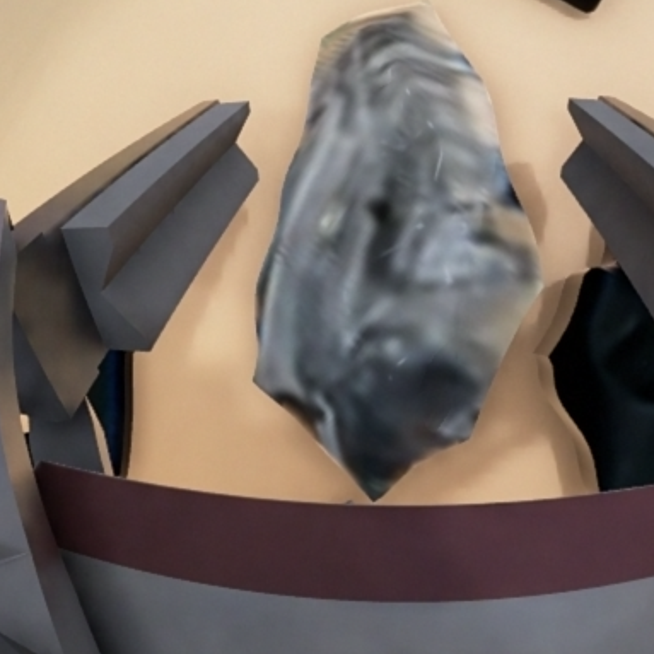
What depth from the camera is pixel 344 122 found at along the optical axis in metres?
0.119

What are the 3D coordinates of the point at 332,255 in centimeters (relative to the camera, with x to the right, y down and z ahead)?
(0.1, -1.7, 11.7)

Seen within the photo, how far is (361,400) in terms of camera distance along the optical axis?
0.113 meters

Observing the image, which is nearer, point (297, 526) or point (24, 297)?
point (297, 526)

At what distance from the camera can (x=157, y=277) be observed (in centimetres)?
7.2

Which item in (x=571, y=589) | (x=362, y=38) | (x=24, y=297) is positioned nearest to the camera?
(x=571, y=589)

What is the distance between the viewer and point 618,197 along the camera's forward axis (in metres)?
0.076

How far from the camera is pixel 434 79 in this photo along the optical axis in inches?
4.41

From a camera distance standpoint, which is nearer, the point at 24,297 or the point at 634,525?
the point at 634,525

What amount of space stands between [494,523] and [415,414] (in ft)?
0.306

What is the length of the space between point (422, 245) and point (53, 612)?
0.346 feet

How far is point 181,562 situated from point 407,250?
0.098 meters

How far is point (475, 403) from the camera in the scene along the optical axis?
123 mm

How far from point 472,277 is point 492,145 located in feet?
0.124

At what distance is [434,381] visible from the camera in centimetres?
11.3

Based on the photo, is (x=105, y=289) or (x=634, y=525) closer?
(x=634, y=525)

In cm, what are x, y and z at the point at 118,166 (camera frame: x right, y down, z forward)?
(-3.3, -2.4, 7.0)

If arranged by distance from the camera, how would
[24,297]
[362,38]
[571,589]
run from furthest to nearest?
[362,38] > [24,297] > [571,589]

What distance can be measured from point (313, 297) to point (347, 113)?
0.048m

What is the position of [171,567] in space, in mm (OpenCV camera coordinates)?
(-8, 12, 21)

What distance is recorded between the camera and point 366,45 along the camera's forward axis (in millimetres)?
116

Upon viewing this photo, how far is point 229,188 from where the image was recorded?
0.322ft
